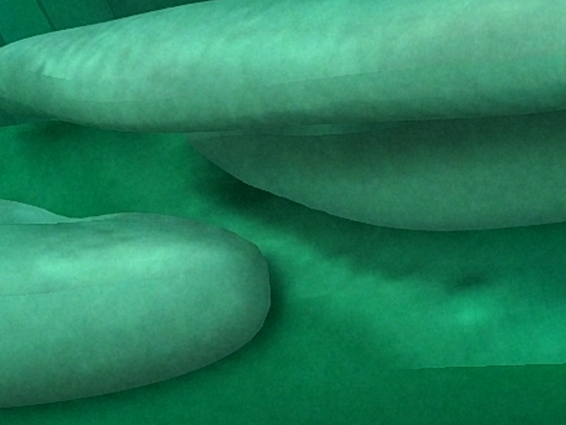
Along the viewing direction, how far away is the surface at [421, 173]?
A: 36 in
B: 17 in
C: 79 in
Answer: B
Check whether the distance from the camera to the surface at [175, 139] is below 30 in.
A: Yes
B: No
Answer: A
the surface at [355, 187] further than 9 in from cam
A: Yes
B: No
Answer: A
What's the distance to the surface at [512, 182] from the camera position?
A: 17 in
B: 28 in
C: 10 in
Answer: A
